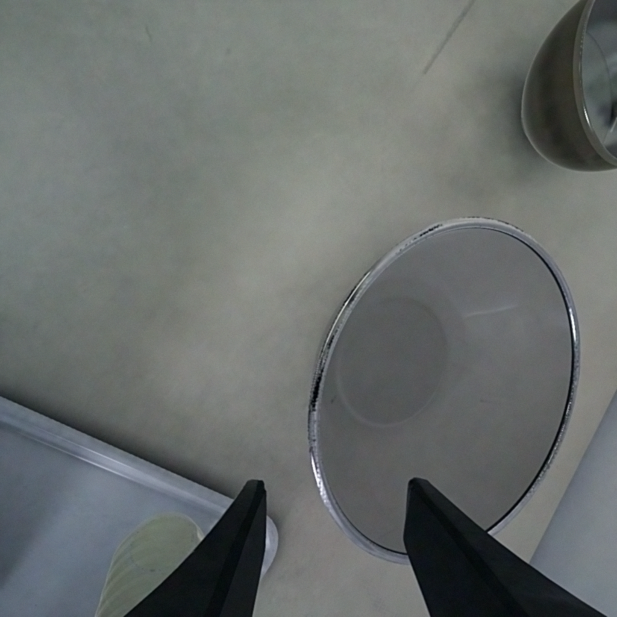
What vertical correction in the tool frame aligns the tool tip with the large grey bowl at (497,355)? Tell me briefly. About 0.7cm up.
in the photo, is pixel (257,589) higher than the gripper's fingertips No.
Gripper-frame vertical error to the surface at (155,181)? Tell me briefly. Should be 13.2cm up.
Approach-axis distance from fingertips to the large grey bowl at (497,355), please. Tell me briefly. About 16.8cm, forward only.
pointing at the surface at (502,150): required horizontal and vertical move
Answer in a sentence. It needs 17.3cm to the right and 19.4cm up.
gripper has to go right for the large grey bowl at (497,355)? Yes.
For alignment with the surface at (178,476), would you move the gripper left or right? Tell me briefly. Going by the photo, left.
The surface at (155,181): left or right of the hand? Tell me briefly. Left, that's it.
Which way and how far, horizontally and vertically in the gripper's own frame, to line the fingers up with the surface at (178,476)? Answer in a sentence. You'd move 9.3cm to the left and 5.4cm down.
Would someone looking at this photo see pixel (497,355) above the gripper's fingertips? Yes.
